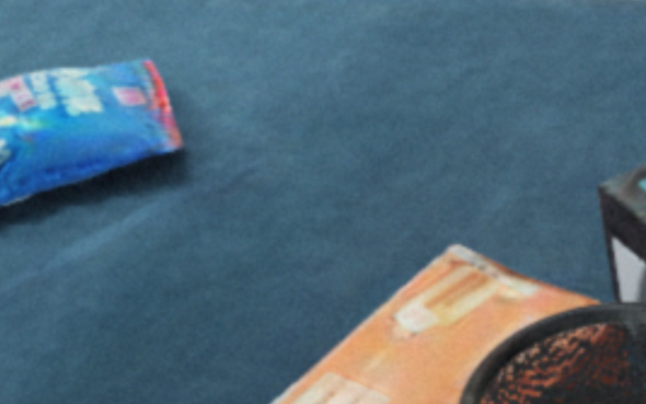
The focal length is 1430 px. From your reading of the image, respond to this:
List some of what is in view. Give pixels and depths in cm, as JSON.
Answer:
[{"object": "blue snack bag", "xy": [88, 112], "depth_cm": 77.4}]

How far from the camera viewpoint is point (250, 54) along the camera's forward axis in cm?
86.3

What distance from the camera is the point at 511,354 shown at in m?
0.45

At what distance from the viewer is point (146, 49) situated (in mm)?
901

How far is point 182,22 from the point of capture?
92.1 cm

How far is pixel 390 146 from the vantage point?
0.74 metres

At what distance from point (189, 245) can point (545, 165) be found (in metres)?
0.18

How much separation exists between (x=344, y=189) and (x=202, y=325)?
11.0cm

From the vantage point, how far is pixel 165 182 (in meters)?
0.76

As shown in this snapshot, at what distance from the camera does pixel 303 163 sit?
0.74m

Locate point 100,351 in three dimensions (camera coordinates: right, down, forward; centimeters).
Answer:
(-9.9, 6.7, 65.2)

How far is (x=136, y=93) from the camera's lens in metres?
0.81

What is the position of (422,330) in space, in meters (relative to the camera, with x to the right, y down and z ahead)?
(0.036, 0.047, 0.522)
